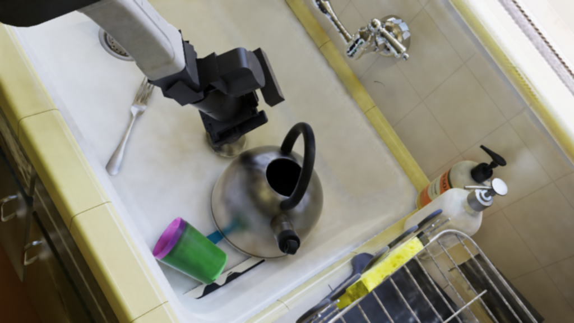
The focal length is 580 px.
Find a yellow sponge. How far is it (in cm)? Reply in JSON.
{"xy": [388, 262], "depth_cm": 69.6}
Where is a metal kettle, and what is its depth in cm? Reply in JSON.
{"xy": [257, 187], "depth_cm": 92.8}
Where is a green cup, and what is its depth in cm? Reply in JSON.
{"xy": [168, 239], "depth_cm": 94.6}
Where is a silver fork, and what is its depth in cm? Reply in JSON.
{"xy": [109, 167], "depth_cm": 97.5}
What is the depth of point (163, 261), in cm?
89.3
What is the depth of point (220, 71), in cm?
82.3
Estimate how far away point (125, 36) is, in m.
0.69
